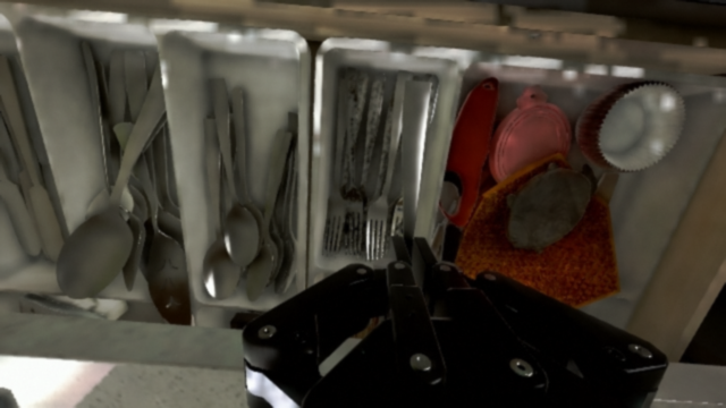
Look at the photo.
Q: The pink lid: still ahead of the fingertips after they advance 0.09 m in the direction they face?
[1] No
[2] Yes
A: 2
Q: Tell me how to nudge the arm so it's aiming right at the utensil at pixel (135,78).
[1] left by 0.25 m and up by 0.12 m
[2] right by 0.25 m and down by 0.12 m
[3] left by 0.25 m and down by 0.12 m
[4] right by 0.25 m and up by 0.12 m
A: 1
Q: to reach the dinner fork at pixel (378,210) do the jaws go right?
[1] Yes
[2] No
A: 2
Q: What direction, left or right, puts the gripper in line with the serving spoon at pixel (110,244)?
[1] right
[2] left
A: 2
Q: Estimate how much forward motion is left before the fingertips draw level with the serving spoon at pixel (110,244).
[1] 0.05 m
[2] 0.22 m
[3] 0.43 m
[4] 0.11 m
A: 4
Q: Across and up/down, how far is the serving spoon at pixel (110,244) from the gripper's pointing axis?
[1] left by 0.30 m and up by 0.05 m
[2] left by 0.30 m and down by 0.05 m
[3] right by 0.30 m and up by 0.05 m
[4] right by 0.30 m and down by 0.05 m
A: 2
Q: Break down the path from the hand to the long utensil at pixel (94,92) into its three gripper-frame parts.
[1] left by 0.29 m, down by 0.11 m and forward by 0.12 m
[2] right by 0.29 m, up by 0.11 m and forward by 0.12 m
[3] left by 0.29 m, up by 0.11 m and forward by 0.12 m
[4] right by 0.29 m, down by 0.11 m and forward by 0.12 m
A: 3
